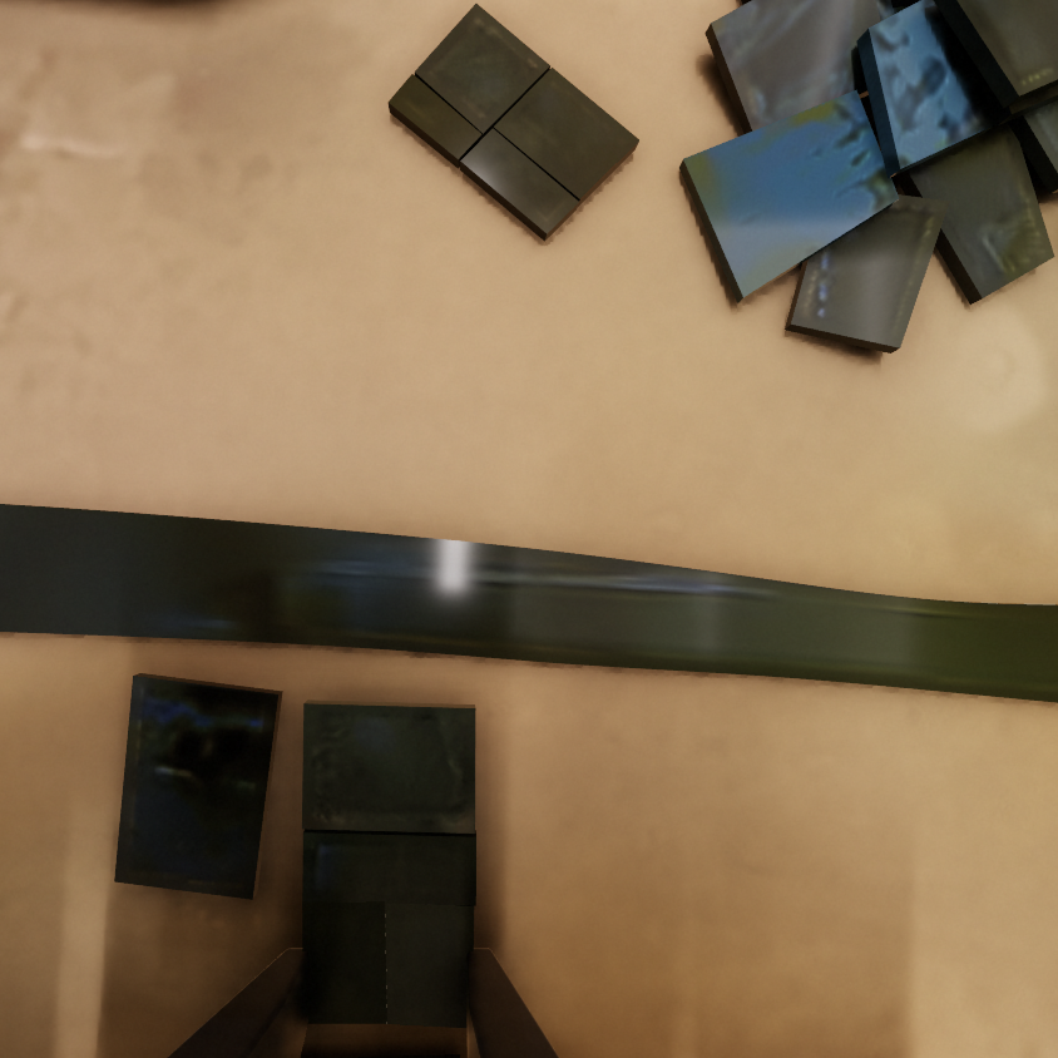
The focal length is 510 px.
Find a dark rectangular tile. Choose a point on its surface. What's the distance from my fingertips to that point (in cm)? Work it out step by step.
Where the fingertips would meet: pixel (383, 977), depth ~ 8.6 cm
Dark rectangular tile: pixel (562, 128), depth ~ 9.2 cm
Forward = object depth - fingertip depth = 9.2 - 8.6 = 0.6 cm
Right of the fingertips ~ 3.2 cm
Down from the fingertips ~ -15.0 cm
Distance = sqrt(forward**2 + right**2 + down**2) = sqrt(0.6**2 + 3.2**2 + (-15.0)**2) = 15.3 cm
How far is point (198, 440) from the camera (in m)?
0.094
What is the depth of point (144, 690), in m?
0.090
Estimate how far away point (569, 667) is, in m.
0.094
